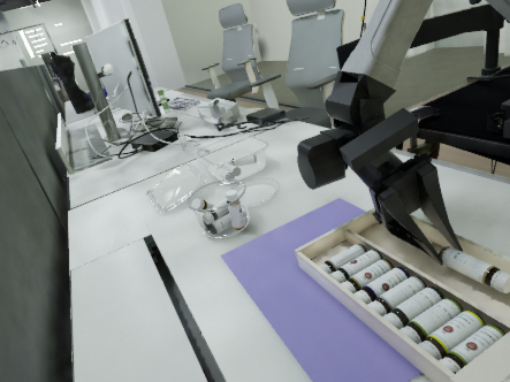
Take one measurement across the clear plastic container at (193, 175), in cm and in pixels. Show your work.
Actual span: about 34.1 cm
Edge pixels: (147, 195), (268, 143)
Apparent span = sqrt((268 - 147)^2 + (195 - 143)^2) = 132 px
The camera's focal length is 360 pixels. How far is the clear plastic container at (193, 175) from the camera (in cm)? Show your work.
Depth = focal length * actual span / apparent span = 360 * 34.1 / 132 = 93.0 cm
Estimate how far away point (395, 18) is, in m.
0.460
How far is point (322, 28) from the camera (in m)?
2.095
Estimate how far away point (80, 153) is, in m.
1.573
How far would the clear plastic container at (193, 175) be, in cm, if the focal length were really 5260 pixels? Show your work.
Depth = focal length * actual span / apparent span = 5260 * 34.1 / 132 = 1358.8 cm
